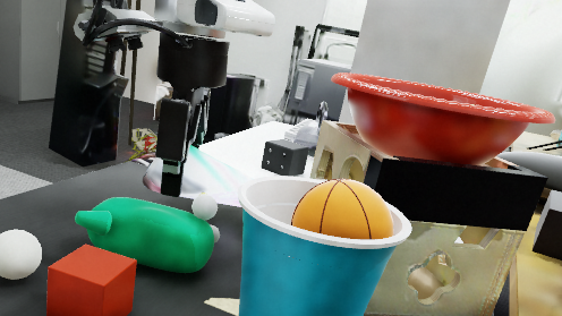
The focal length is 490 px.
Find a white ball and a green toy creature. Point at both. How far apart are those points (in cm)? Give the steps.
White ball: at (11, 257), depth ≈ 36.3 cm
Green toy creature: at (171, 248), depth ≈ 41.4 cm
Gap in the image plane ≈ 11.4 cm
Depth gap = 41.4 - 36.3 = 5.1 cm
Straight-line distance = √(gap in the image plane² + depth gap²) = √(11.4² + 5.1²) = 12.5 cm
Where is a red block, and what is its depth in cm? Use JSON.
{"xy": [92, 305], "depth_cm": 32.1}
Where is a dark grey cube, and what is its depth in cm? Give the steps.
Pixel: (277, 155)
Opposite edges: (263, 153), (305, 162)
Size in pixels = √((305 - 263)² + (162 - 153)²) = 43 px
Physical size ≈ 9.8 cm
Distance from the camera = focal length × physical size / size in pixels = 490 × 9.8 / 43 = 111.7 cm
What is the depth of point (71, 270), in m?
0.325
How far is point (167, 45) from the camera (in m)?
0.487
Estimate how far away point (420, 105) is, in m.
0.352
